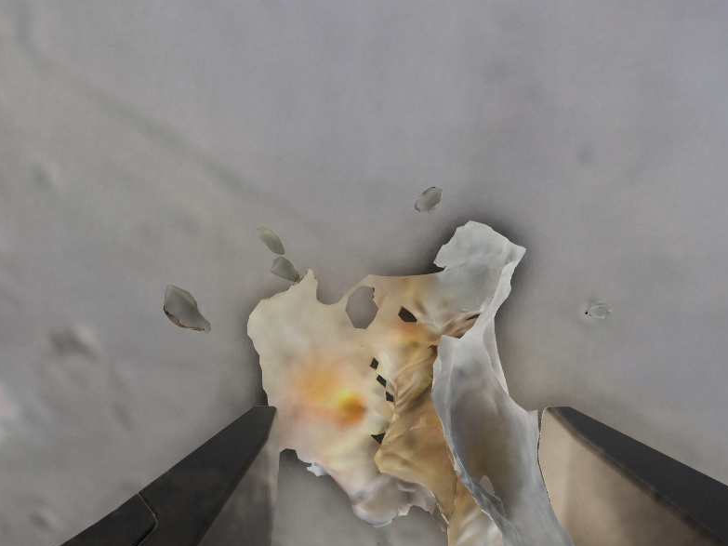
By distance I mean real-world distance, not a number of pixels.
The segment joining the spot at (535, 495) and the spot at (301, 348) has a length of 2 inches.
The segment joining the jagged fragment at pixel (452, 352) and the spot at (647, 478) has a length of 1 inch.
The segment joining the spot at (149, 527) and the spot at (495, 357) has a length of 2 inches.
Looking through the camera, the spot at (301, 348) is about 5 inches away.
From the look of it, the jagged fragment at pixel (452, 352) is 4 inches from the camera.
The depth of the spot at (373, 419) is 5 inches.
The spot at (495, 357) appears at a camera distance of 4 inches.
